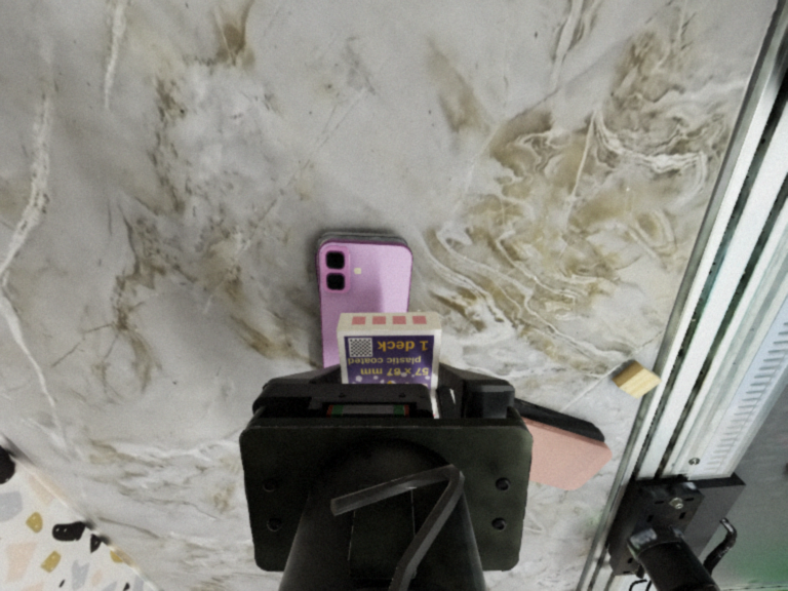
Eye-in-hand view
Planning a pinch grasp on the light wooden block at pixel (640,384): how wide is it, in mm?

32 mm

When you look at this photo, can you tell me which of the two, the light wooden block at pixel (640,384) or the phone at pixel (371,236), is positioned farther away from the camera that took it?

the light wooden block

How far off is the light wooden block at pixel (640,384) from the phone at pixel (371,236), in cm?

30.4 cm

